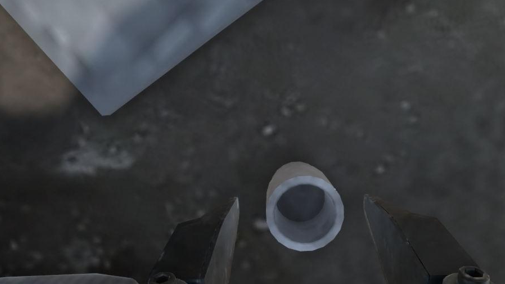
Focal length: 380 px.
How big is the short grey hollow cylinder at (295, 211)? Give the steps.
Actual size ≈ 2.7 cm
Edge pixels: (270, 231), (331, 184)
Size in the image = √((331 - 270)² + (231 - 184)²) = 77 px
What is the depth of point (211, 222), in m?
0.104
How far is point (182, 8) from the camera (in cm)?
15.3
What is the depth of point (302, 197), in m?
0.153
